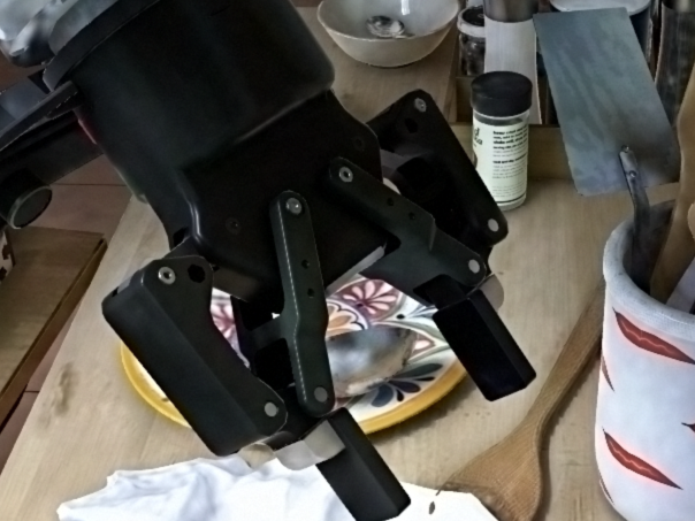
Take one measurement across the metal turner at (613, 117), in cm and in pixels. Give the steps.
Physical size ≈ 15.4 cm
Endpoints: (587, 9), (648, 255)
Size in pixels = √((648 - 587)² + (255 - 9)²) = 253 px
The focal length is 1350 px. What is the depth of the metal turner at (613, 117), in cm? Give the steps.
Depth = focal length × physical size / size in pixels = 1350 × 15.4 / 253 = 82.2 cm
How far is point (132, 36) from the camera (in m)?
0.381
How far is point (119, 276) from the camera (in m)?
1.093
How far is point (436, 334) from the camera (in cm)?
100.1
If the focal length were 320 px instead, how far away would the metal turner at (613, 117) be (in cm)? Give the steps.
Depth = focal length × physical size / size in pixels = 320 × 15.4 / 253 = 19.5 cm
